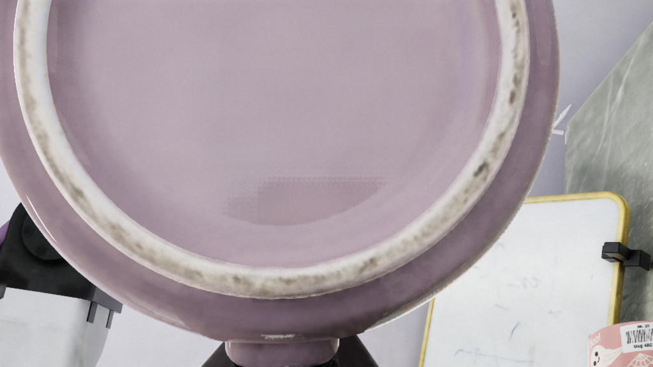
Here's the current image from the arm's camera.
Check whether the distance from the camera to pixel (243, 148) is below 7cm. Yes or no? no
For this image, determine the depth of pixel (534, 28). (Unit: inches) 3.7in
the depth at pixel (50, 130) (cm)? 8.8cm
